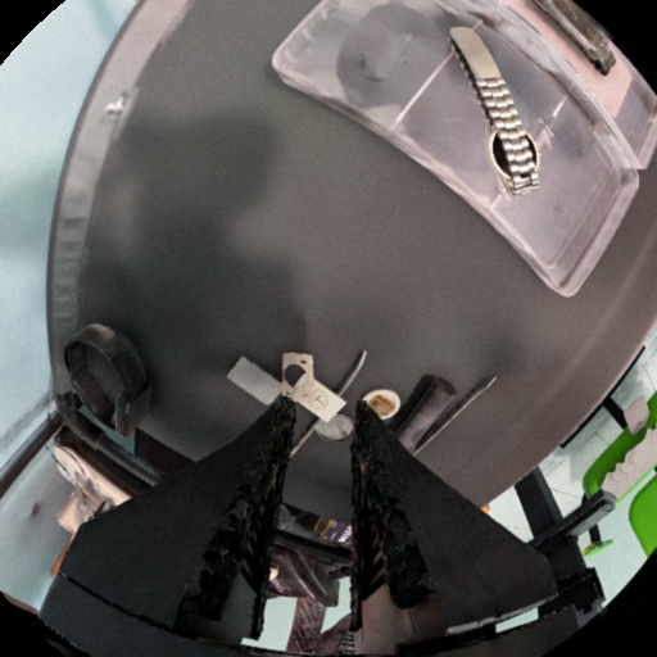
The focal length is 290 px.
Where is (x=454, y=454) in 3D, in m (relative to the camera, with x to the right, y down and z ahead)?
(0.088, 0.088, 0.176)

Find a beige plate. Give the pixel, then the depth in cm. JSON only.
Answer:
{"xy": [298, 397], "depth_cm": 15.6}

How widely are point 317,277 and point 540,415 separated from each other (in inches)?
6.63

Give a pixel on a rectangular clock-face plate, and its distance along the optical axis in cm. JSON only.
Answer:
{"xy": [326, 408], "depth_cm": 15.6}

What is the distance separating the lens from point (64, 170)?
0.306 feet

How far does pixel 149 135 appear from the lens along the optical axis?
0.343 feet

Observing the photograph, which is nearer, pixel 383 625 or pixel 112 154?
pixel 383 625

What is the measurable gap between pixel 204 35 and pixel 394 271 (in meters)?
0.16

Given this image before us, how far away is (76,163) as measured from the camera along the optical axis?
0.10 meters

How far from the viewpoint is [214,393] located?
0.548ft

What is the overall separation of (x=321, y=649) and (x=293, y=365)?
1.137 ft

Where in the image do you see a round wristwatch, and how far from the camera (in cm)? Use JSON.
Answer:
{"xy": [480, 69], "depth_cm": 7.4}

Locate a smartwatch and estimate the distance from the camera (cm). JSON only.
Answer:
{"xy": [122, 358], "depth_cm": 14.1}

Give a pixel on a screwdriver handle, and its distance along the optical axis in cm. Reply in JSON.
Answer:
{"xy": [426, 411], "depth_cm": 14.3}

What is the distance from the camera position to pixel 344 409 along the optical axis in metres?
0.16

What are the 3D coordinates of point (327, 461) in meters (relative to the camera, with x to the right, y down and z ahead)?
(0.000, 0.091, 0.185)

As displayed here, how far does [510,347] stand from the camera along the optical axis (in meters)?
0.14

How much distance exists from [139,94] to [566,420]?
0.32m

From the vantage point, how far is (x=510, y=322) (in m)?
0.13

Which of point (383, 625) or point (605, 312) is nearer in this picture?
point (383, 625)

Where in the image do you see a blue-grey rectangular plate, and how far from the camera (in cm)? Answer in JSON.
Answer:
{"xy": [264, 388], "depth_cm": 15.8}

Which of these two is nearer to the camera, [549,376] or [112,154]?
[112,154]

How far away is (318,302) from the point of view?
0.449 feet
